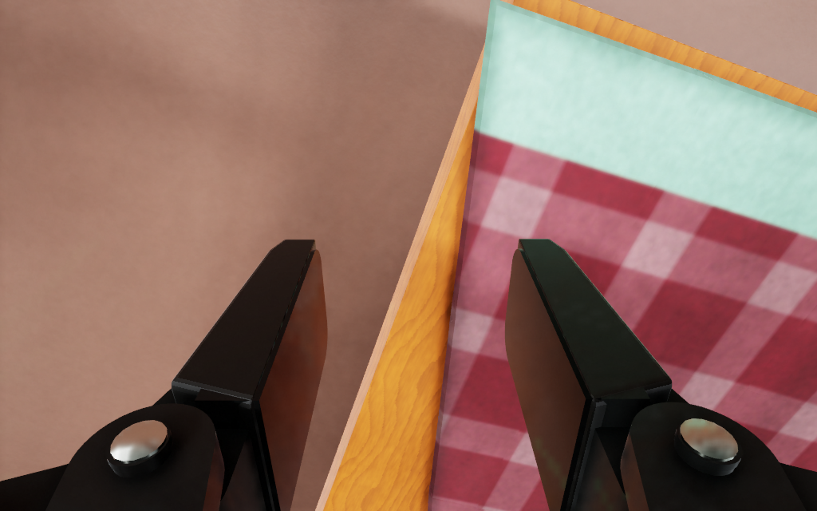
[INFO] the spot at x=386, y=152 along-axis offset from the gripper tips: 143 mm
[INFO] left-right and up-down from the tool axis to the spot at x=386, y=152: 11 mm left; 15 mm down
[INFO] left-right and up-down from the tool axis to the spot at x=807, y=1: 158 mm right; 46 mm up
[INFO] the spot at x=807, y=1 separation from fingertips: 218 mm
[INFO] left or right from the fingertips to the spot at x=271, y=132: left
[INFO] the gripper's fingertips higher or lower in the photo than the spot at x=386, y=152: lower
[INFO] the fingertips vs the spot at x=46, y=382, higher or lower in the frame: higher
